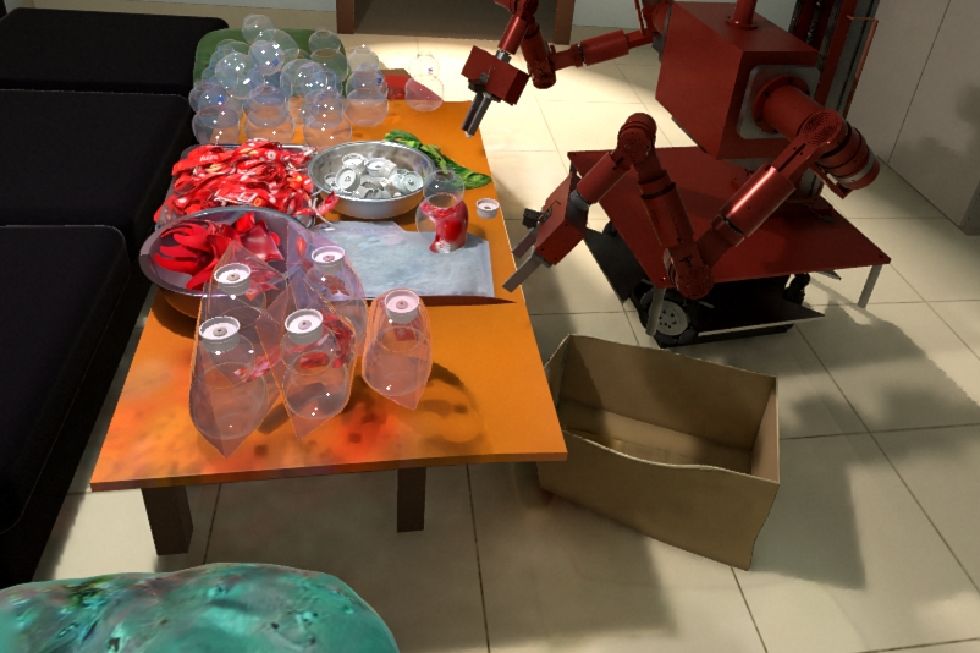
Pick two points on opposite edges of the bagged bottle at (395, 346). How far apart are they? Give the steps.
True size ≈ 9.6 cm
Edges: (365, 342), (432, 352)
Size in pixels = √((432 − 365)² + (352 − 342)²) = 68 px
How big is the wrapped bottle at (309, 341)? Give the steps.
True size ≈ 19.3 cm
Edges: (288, 286), (337, 414)
Size in pixels = √((337 − 288)² + (414 − 286)²) = 137 px
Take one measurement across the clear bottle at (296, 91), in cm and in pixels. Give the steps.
True size ≈ 12.9 cm
Edges: (286, 112), (312, 61)
Size in pixels = √((312 − 286)² + (112 − 61)²) = 57 px
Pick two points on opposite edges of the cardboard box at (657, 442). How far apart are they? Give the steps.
True size ≈ 32.4 cm
Edges: (637, 531), (678, 353)
Size in pixels = √((678 − 637)² + (531 − 353)²) = 183 px
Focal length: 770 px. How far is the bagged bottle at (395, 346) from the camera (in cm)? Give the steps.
Depth = focal length × true size / size in pixels = 770 × 9.6 / 68 = 108.7 cm
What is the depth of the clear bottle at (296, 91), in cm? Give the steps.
Depth = focal length × true size / size in pixels = 770 × 12.9 / 57 = 174.3 cm
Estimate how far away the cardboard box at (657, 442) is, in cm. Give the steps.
Depth = focal length × true size / size in pixels = 770 × 32.4 / 183 = 136.3 cm
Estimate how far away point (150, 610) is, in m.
0.870
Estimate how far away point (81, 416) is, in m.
1.302
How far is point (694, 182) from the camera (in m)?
1.860
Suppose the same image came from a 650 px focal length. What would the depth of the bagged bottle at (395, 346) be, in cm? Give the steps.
Depth = focal length × true size / size in pixels = 650 × 9.6 / 68 = 91.8 cm
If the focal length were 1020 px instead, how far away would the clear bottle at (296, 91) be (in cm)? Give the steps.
Depth = focal length × true size / size in pixels = 1020 × 12.9 / 57 = 230.8 cm
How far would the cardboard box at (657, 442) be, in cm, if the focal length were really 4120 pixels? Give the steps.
Depth = focal length × true size / size in pixels = 4120 × 32.4 / 183 = 729.4 cm
